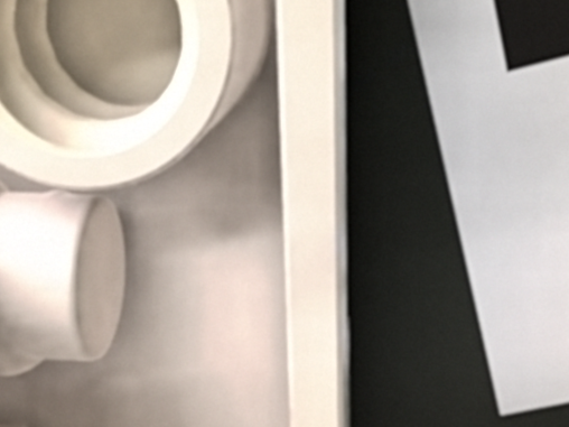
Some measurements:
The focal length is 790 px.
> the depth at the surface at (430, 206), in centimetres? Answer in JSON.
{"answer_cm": 11.2}
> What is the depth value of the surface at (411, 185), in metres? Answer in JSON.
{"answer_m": 0.112}
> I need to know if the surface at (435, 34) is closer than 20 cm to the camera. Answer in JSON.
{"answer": true}
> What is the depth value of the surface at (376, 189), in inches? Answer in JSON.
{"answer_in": 4.4}
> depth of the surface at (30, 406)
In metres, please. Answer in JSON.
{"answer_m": 0.119}
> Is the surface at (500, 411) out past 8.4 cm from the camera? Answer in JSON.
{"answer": true}
